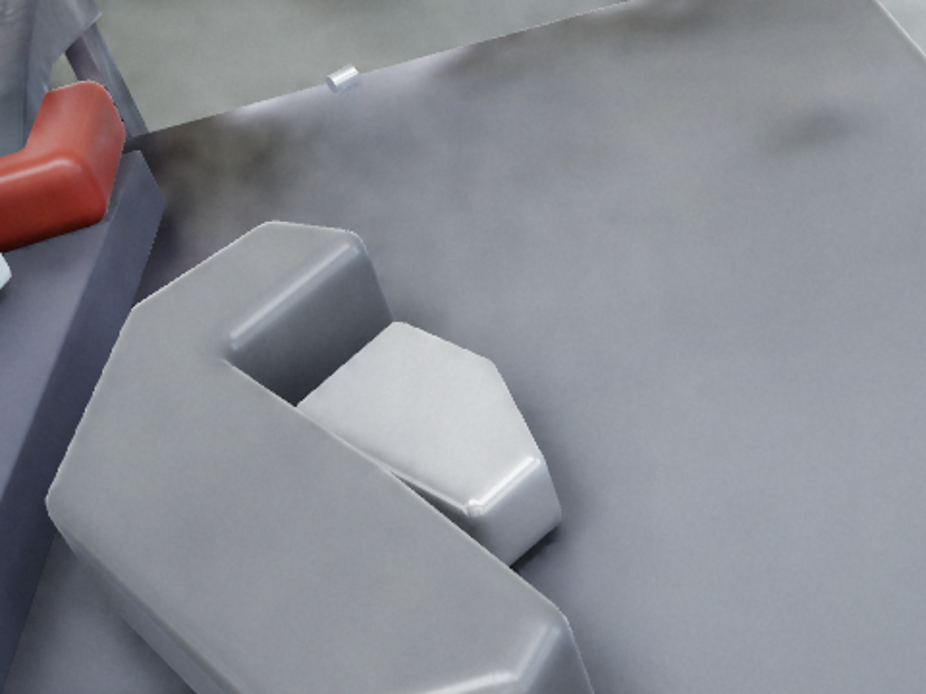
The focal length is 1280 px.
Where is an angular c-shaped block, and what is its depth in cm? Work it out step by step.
Location: (244, 488)
Opposite edges: (63, 457), (544, 457)
Apparent span = 544 - 63 = 481 px
True span: about 5.8 cm
Depth = focal length * true span / apparent span = 1280 * 5.8 / 481 = 15.4 cm
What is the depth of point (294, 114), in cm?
27.9
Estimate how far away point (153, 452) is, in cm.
15.0
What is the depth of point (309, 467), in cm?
14.1
